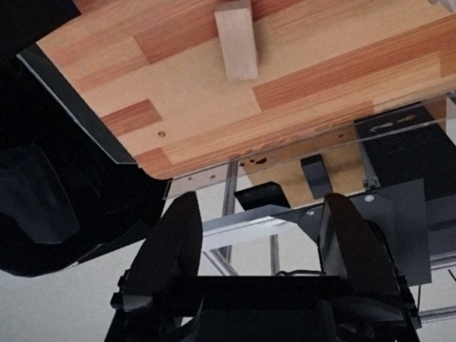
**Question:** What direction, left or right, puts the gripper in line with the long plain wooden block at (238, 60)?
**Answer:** left

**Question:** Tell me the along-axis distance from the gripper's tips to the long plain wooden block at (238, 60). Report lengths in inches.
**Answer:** around 7.2 in

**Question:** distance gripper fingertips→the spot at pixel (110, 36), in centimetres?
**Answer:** around 25.4 cm

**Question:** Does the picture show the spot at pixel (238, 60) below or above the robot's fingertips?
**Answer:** above

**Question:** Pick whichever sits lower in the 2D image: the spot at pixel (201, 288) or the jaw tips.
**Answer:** the spot at pixel (201, 288)

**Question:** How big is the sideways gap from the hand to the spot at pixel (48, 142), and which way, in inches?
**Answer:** 10.7 in to the left

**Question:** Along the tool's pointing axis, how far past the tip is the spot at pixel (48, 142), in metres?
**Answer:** around 0.238 m

